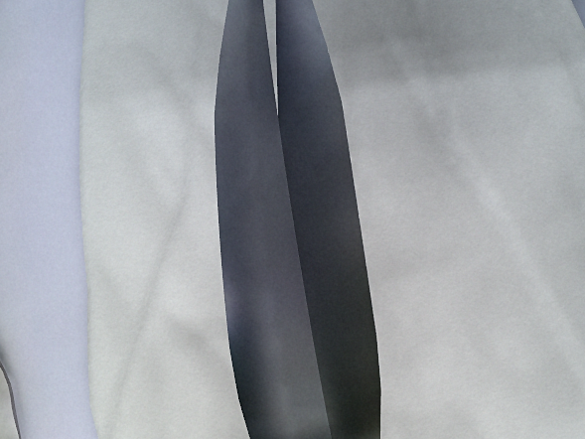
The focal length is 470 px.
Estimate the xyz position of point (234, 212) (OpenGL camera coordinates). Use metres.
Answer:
(-0.012, 0.002, -0.101)

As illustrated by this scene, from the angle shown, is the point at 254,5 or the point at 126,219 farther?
the point at 126,219

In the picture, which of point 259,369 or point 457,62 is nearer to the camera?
point 259,369

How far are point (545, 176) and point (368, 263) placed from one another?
0.118 meters

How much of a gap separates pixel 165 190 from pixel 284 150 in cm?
19.1

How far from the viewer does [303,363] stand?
103 millimetres

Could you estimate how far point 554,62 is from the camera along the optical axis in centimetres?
25.8

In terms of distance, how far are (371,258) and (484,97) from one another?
0.391 ft

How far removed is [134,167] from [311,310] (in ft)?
0.693

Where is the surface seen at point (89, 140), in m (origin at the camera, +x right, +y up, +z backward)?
(-0.134, 0.051, -0.286)

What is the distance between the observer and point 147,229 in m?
0.271

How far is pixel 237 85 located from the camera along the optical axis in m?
0.099

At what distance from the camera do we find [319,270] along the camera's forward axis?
0.331 feet

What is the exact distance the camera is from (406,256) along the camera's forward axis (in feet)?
0.827

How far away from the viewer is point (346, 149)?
0.097 m

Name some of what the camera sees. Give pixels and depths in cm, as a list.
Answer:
- black handled scissors (318, 243): 10.0 cm

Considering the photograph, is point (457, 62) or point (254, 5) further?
point (457, 62)

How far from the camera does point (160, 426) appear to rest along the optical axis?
9.79 inches
